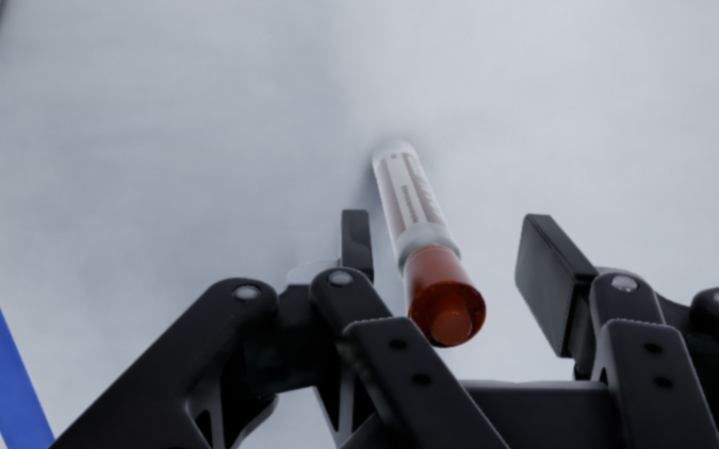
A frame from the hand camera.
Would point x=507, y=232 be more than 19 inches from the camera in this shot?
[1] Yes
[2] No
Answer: 2
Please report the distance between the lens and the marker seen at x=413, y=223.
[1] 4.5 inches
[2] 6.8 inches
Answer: 2
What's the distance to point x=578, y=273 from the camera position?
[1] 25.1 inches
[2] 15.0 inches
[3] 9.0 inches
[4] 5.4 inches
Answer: 4
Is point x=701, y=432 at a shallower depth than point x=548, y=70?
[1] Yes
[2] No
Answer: 1
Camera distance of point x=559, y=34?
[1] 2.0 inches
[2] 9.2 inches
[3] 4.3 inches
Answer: 2
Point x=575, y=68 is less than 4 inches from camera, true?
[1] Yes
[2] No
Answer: 2
